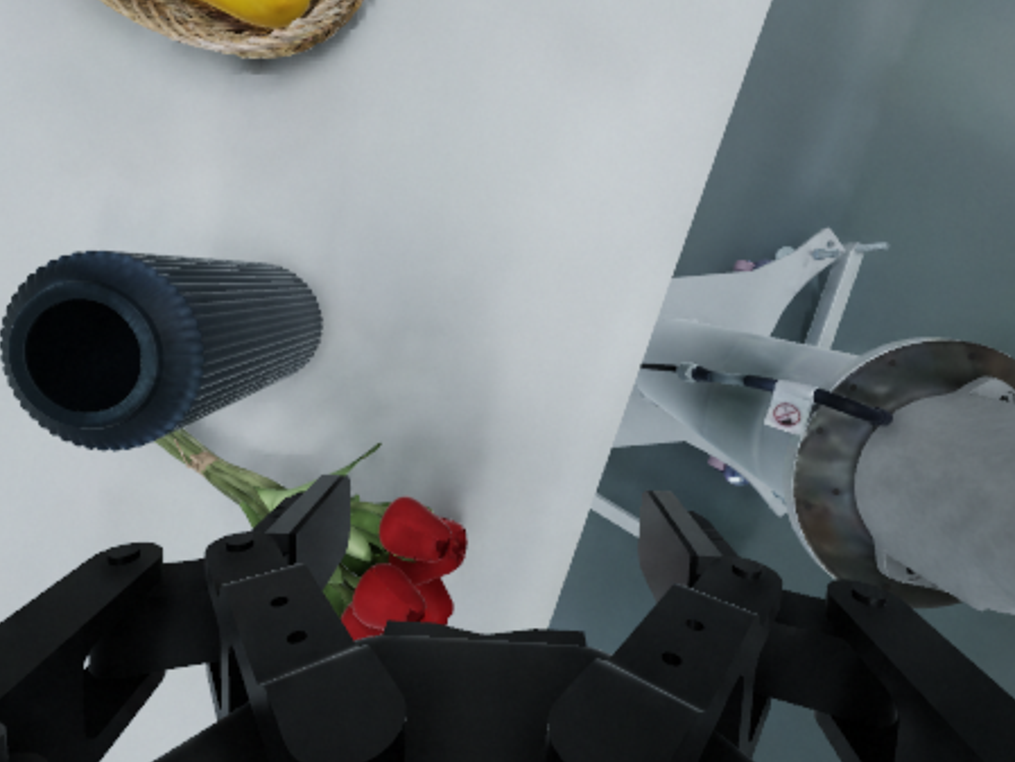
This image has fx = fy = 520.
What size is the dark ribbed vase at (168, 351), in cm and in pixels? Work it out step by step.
Real size ≈ 18.2 cm
Edge pixels: (2, 351), (313, 351)
Size in pixels = 313 − 2 = 311 px
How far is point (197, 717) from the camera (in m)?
0.47
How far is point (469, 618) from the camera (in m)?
0.46
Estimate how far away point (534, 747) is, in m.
0.06
